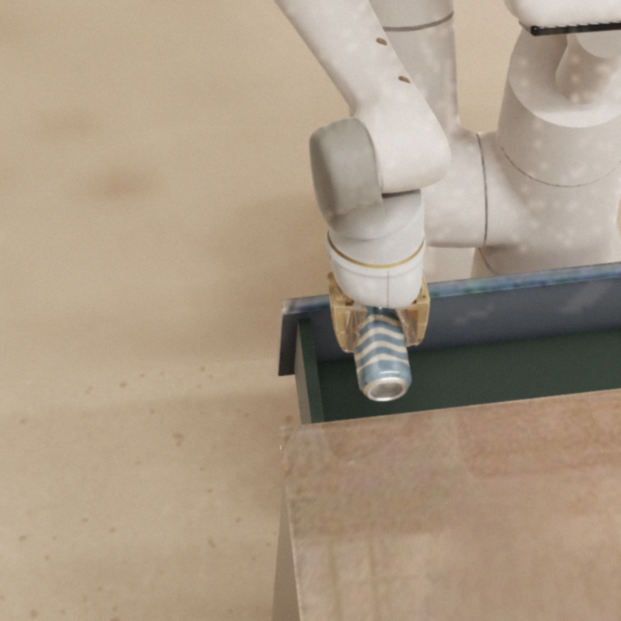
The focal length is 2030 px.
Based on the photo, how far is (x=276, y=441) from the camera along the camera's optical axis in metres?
2.893

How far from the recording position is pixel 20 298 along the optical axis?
3023 mm

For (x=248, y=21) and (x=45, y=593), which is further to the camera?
(x=248, y=21)

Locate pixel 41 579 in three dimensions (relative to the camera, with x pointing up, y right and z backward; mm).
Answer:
(-370, -370, -2793)

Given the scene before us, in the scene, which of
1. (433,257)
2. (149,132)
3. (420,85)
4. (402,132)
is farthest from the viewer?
(149,132)

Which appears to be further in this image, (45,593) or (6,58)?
(6,58)

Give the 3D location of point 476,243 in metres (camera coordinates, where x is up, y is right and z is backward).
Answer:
(0.073, 0.182, -2.225)

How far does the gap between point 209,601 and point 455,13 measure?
1078 mm

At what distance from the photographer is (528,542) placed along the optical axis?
192.6 centimetres

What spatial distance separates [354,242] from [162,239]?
121.3 centimetres

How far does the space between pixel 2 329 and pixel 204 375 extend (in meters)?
0.310

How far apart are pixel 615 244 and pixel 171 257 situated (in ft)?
2.239

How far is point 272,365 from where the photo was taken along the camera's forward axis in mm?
2956

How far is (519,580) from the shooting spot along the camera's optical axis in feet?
6.253

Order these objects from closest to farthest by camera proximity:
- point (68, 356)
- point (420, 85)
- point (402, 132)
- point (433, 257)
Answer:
point (402, 132)
point (420, 85)
point (433, 257)
point (68, 356)

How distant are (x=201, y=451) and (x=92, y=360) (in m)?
0.223

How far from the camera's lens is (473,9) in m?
3.281

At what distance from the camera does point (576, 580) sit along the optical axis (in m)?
1.905

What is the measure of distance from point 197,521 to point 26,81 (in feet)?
2.701

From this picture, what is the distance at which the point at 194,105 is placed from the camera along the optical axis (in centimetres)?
319.6

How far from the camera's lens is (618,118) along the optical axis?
2051 millimetres

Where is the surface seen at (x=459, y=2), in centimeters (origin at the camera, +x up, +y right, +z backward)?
(49.8, 24.2, -328.8)

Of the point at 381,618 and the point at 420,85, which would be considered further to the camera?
the point at 420,85
